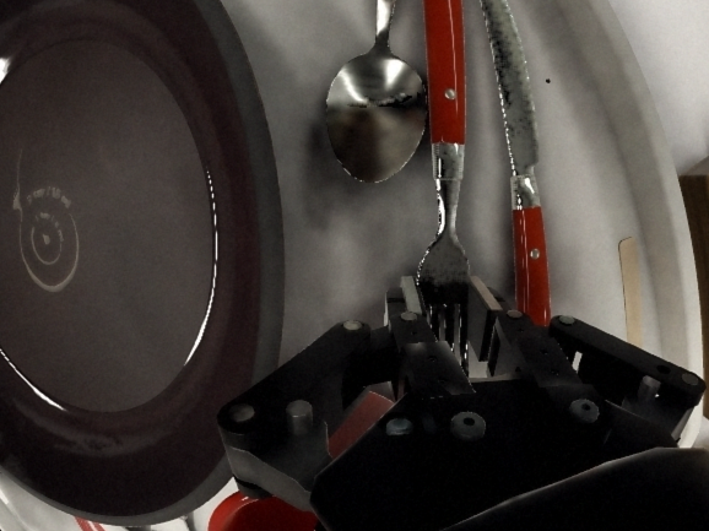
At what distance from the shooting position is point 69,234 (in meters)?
0.166

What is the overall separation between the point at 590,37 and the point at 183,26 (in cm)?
18.6

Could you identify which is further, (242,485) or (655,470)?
(242,485)

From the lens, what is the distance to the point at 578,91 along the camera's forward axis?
149mm

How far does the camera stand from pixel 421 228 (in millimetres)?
165

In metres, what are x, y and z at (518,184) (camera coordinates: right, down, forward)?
(0.071, -0.034, 0.152)

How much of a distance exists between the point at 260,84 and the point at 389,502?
16.4 cm

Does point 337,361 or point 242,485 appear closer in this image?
point 242,485

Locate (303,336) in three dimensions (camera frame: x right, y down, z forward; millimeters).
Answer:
(-24, 34, 177)

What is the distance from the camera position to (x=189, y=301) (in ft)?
0.561

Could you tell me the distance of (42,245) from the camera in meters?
0.169

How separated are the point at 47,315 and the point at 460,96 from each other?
253 millimetres

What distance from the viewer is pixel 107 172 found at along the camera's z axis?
0.524 feet

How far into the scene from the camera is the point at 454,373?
0.278 feet

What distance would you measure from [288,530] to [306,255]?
138 millimetres

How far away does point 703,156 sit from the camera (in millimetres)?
155

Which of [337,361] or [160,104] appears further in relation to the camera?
[160,104]
